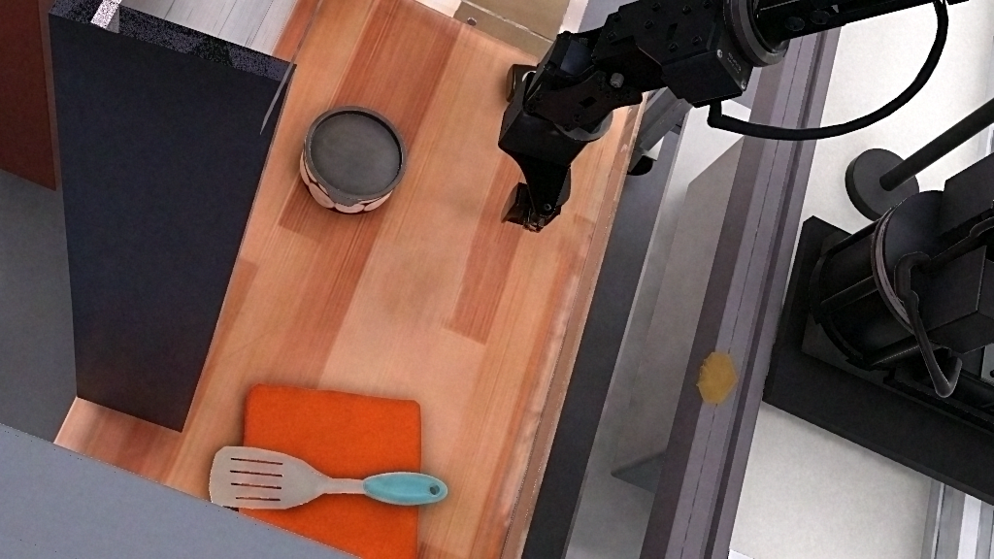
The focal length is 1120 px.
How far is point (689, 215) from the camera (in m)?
1.192
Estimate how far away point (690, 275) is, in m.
1.112
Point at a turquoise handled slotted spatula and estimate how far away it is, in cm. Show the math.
Position in the image: (306, 486)
Opposite edges: (210, 474), (446, 495)
Apparent size = √((446 - 210)² + (495 - 474)²) = 237 px
Actual size ≈ 13.8 cm
Depth = focal length · actual size / apparent size = 1120 · 13.8 / 237 = 65.2 cm
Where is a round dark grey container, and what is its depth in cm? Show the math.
Position in the image: (354, 141)
Opposite edges: (327, 208), (376, 111)
Apparent size = √((376 - 327)² + (208 - 111)²) = 109 px
Actual size ≈ 7.1 cm
Depth = focal length · actual size / apparent size = 1120 · 7.1 / 109 = 73.0 cm
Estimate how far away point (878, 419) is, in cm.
73.7
